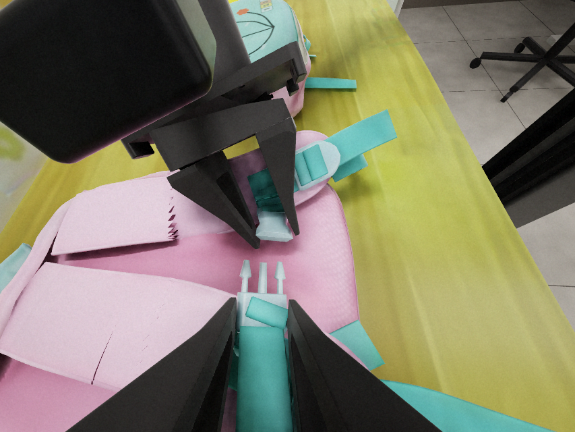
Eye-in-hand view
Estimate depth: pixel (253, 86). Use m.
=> 0.112 m.
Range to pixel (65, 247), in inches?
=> 6.5 in.
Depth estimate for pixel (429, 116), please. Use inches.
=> 12.7 in.
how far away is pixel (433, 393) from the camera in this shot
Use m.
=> 0.108 m.
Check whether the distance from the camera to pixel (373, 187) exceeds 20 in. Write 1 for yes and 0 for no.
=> 0
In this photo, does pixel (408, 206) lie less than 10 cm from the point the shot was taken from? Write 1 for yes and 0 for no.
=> 0
